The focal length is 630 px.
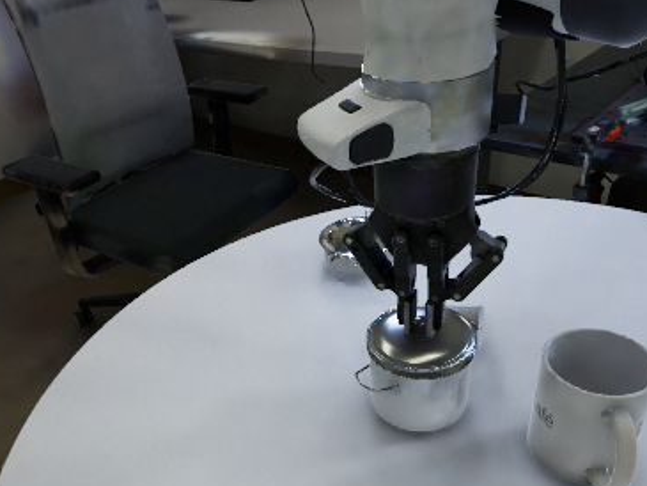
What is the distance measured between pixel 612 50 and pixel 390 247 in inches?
44.01

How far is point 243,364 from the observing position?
2.126ft

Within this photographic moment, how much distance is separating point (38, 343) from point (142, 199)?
701mm

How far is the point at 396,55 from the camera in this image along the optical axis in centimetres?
40.5

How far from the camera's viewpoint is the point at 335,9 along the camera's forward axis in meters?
2.148

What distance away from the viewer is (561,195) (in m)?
2.272

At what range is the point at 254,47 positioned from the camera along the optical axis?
1.828 m

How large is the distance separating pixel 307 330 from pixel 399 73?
355 millimetres

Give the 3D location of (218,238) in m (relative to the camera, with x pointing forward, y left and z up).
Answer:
(1.428, 0.242, 0.007)

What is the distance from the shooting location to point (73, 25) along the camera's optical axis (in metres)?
1.457

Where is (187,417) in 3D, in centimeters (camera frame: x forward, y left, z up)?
(58.5, 13.3, -16.9)

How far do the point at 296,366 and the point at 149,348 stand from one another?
171 mm

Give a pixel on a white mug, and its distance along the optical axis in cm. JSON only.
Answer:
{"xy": [598, 415], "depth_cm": 45.6}

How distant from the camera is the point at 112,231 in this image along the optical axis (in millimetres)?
1423

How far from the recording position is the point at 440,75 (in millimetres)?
401
